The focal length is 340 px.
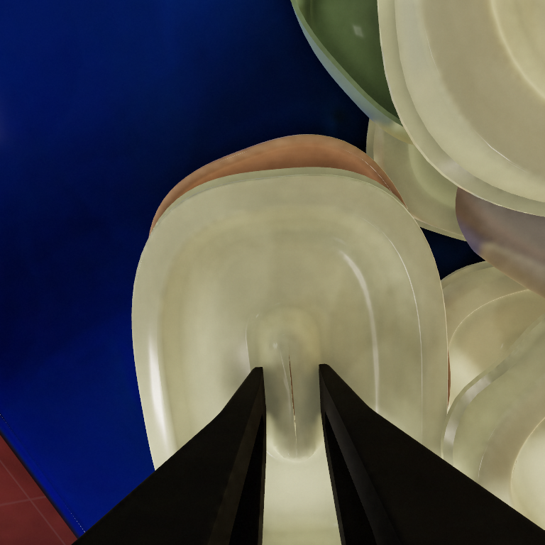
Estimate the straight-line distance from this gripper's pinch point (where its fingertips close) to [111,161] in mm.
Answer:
118

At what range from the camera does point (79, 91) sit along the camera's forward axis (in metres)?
0.137

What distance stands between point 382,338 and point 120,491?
210mm

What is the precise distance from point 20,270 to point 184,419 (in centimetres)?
12.2

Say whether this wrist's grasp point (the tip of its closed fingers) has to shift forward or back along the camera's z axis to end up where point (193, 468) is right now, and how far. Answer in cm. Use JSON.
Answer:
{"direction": "back", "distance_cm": 5.6}

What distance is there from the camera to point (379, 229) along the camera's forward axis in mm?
92

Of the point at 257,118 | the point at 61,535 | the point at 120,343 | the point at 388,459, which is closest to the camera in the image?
the point at 388,459

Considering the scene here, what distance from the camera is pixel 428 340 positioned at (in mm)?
98

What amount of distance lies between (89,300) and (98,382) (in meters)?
0.050

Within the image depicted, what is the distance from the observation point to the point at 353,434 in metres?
0.065

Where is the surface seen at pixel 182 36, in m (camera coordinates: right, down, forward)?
(-0.034, -0.089, 0.128)

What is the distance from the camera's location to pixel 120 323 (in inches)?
6.84

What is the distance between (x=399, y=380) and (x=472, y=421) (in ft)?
0.071

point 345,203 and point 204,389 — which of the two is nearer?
point 345,203

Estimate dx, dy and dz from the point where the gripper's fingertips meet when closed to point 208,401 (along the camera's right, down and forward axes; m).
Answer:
(-0.028, 0.008, 0.003)

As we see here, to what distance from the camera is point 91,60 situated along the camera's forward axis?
0.133 m

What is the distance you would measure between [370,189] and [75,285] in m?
0.150

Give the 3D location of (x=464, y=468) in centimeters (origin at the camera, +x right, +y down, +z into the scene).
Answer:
(5.4, 5.5, 9.6)

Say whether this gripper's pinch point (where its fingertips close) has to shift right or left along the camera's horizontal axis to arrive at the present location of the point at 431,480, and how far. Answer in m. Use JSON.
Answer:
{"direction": "right", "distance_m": 0.017}

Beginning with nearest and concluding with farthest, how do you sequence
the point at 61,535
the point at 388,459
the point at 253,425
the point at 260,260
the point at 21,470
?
the point at 388,459
the point at 253,425
the point at 260,260
the point at 21,470
the point at 61,535

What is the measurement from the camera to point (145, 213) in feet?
0.501

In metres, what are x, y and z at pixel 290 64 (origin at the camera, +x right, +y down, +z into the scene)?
(0.007, -0.079, 0.128)

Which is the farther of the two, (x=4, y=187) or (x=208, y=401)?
(x=4, y=187)

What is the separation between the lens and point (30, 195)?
0.505 feet

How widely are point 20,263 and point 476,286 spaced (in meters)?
0.210

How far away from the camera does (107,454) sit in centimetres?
20.7

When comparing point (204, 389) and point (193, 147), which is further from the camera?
point (193, 147)
